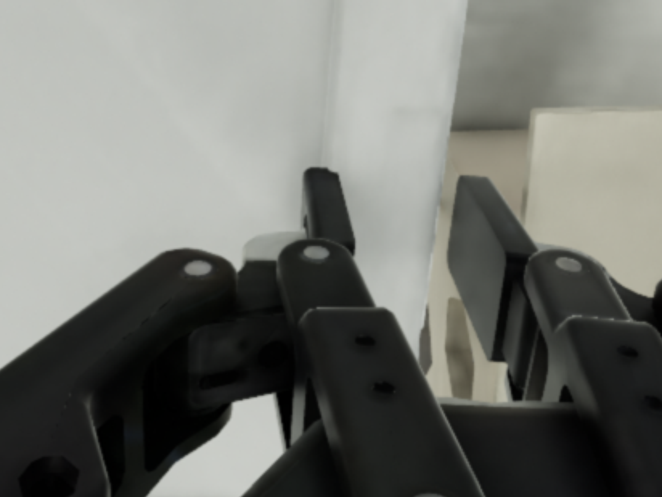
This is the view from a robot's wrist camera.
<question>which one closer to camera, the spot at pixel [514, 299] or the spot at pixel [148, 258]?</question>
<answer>the spot at pixel [514, 299]</answer>
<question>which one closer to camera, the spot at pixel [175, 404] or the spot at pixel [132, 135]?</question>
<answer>the spot at pixel [175, 404]</answer>
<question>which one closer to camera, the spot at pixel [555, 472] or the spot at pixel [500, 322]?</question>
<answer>the spot at pixel [555, 472]</answer>
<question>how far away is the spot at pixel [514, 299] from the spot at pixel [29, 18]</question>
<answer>0.104 m</answer>
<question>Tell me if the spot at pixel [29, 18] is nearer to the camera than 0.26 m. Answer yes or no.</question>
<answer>yes</answer>
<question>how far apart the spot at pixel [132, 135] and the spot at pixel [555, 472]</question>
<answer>0.105 m</answer>
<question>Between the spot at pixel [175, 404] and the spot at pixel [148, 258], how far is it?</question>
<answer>0.058 m</answer>
